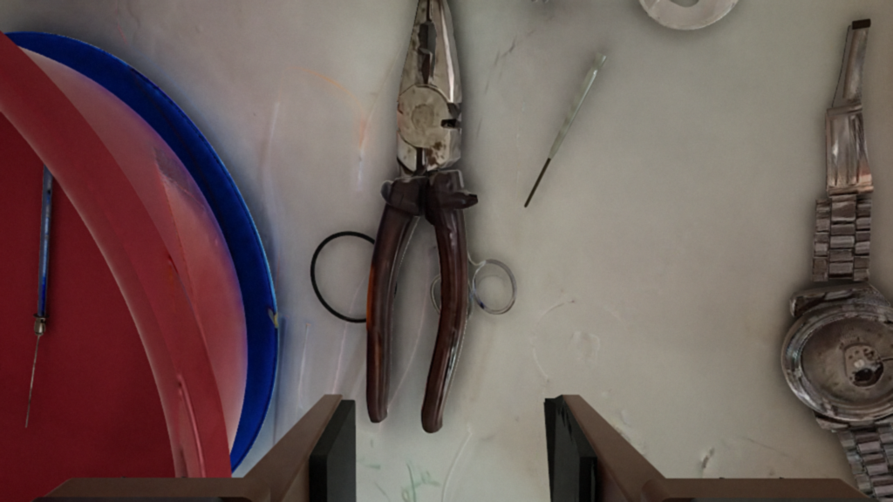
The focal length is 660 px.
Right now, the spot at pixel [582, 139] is 16.8 centimeters from the gripper tips.
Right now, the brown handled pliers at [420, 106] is 16.9 centimeters from the gripper tips.
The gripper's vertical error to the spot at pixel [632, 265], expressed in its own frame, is 3.2 centimeters up.
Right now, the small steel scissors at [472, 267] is 16.0 centimeters from the gripper tips.
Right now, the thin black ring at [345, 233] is 18.7 centimeters from the gripper tips.
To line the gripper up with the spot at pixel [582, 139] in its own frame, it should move 5.5 centimeters right and 8.5 centimeters up.
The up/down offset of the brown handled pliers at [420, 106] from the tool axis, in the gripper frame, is 9.9 centimeters up.
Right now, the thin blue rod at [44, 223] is 32.3 centimeters from the gripper tips.
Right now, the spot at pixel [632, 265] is 16.1 centimeters from the gripper tips.
